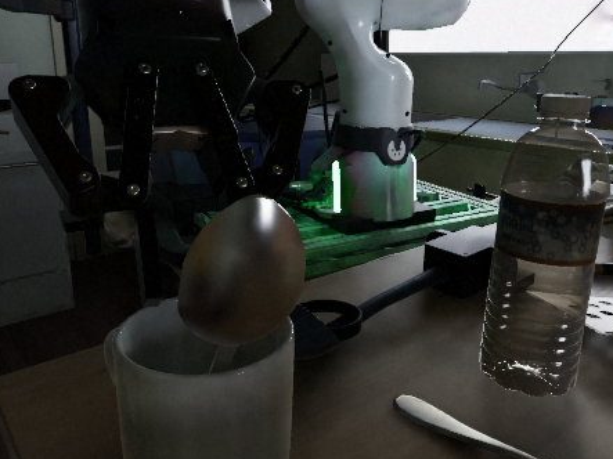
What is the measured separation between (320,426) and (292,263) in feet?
0.664

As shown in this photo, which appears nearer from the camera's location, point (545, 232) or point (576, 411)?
point (545, 232)

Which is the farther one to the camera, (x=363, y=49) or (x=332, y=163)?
(x=332, y=163)

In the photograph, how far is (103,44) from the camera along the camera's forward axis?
240mm

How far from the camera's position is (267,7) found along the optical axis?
1.108ft

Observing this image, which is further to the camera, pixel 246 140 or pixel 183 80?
pixel 246 140

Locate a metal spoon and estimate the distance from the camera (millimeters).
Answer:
(229,289), 168 millimeters

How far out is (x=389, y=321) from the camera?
1.565 ft

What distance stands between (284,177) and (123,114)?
75mm

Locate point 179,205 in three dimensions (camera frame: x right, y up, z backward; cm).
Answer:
(-20.9, 4.0, -88.4)

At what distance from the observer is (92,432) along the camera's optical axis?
13.15 inches

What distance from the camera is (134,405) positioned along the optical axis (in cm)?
22.7

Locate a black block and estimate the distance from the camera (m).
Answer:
[461,263], 0.510 m

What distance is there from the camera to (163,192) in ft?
3.069

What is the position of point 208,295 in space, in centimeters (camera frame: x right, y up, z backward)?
(-3.1, -2.0, -17.0)

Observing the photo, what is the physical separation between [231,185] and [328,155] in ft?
2.115

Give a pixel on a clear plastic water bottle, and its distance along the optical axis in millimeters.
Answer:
(556, 199), 324 millimeters

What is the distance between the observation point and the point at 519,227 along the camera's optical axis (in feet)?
1.125

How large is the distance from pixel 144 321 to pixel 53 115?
0.357 ft

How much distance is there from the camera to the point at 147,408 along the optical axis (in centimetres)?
22.3
